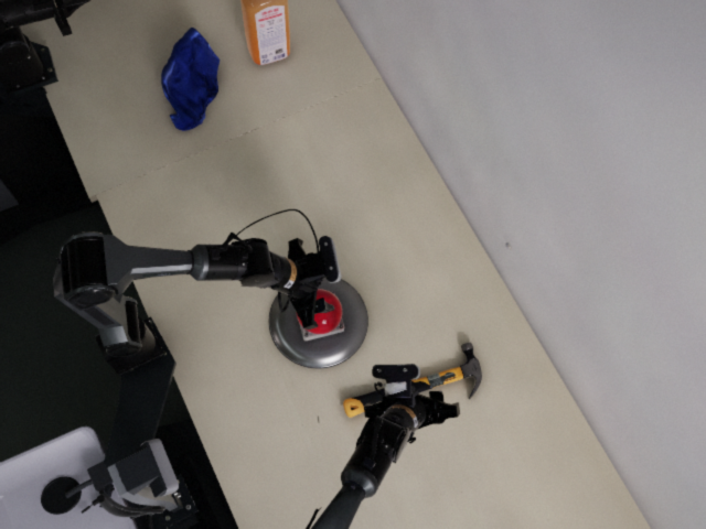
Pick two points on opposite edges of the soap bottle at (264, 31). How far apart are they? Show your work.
Real size ≈ 9.9 cm
Edge pixels: (244, 32), (290, 30)
Apparent size = √((290 − 244)² + (32 − 30)²) = 46 px
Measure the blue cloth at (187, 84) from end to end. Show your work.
Real size ≈ 19.3 cm
Edge pixels: (172, 120), (207, 43)
Apparent size = √((207 − 172)² + (120 − 43)²) = 85 px
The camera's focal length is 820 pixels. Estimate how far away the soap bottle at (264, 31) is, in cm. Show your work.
Depth = focal length × real size / apparent size = 820 × 9.9 / 46 = 176.5 cm
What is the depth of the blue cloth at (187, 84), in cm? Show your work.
Depth = focal length × real size / apparent size = 820 × 19.3 / 85 = 186.2 cm
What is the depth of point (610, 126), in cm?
111.2
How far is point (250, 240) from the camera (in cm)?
130.2
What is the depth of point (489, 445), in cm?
158.9
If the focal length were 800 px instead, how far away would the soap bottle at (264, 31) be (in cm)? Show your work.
Depth = focal length × real size / apparent size = 800 × 9.9 / 46 = 172.2 cm
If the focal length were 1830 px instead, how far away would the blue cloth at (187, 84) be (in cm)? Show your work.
Depth = focal length × real size / apparent size = 1830 × 19.3 / 85 = 415.5 cm
